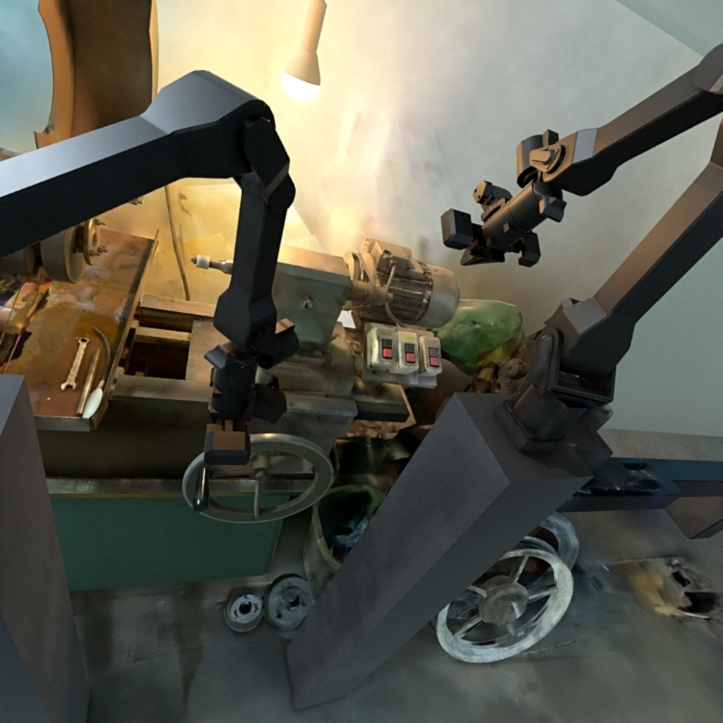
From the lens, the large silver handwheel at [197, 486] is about 67.8 cm away.
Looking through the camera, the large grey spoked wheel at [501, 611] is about 122.5 cm away.
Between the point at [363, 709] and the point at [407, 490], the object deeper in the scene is the point at [363, 709].
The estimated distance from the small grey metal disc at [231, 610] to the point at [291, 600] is 17.3 cm.
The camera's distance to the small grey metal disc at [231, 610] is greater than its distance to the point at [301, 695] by 15.4 cm.
